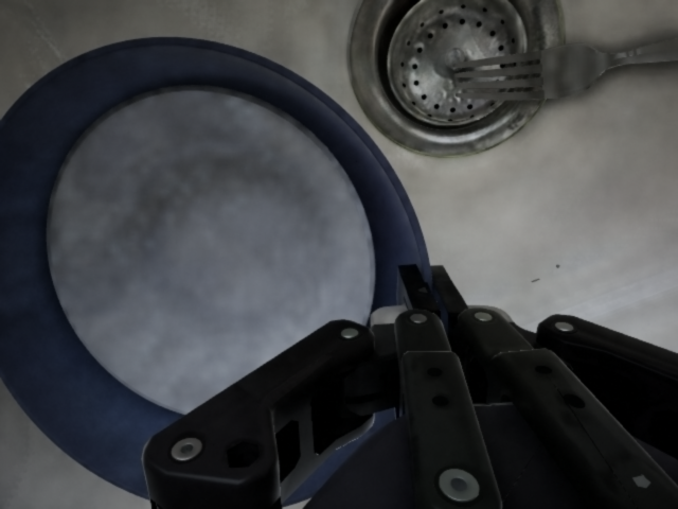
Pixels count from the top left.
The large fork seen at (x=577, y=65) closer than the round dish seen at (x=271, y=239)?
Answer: nope
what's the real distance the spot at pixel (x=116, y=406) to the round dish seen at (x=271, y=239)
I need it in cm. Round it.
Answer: Roughly 10 centimetres in a straight line.
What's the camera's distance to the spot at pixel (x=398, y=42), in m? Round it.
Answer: Its depth is about 0.30 metres.
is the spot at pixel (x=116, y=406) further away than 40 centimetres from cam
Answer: nope
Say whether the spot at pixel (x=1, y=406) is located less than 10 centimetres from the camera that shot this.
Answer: nope
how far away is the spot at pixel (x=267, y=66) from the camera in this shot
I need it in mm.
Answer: I'd estimate 142 millimetres.
